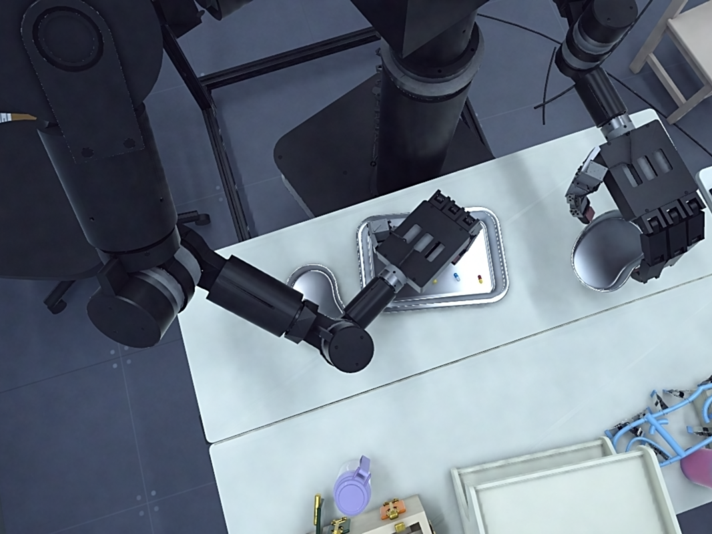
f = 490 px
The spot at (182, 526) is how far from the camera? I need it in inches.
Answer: About 62.7 inches.
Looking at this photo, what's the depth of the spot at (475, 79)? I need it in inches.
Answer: The depth is 76.5 inches.
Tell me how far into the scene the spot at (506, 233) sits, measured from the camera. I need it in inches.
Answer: Approximately 41.1 inches.
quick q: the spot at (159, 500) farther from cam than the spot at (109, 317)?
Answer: Yes
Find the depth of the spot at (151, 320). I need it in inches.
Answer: 23.5 inches or so.
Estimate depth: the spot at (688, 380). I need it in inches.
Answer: Roughly 38.0 inches.
